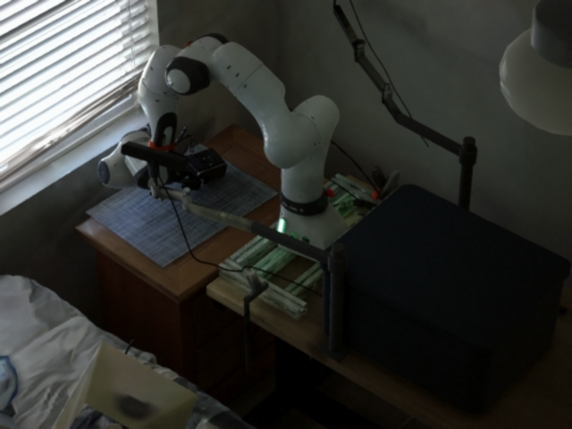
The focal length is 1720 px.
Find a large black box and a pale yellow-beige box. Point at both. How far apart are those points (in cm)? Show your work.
Large black box: at (477, 315), depth ≈ 406.3 cm
Pale yellow-beige box: at (122, 379), depth ≈ 383.2 cm
Gap in the image plane ≈ 82.4 cm
Depth gap = 406.3 - 383.2 = 23.1 cm
Total distance = √(gap in the image plane² + depth gap²) = √(82.4² + 23.1²) = 85.6 cm
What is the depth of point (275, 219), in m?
4.89
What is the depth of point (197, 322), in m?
4.84
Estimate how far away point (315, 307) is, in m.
4.47
